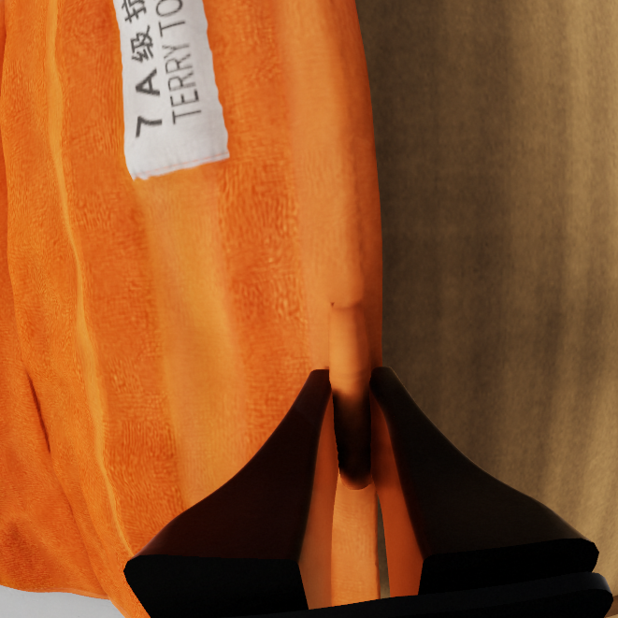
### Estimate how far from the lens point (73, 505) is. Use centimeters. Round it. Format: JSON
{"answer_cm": 22}

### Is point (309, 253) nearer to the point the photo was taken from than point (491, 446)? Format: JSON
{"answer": true}

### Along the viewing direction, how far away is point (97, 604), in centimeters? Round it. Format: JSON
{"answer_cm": 26}

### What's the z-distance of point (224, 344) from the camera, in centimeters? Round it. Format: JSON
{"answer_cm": 13}

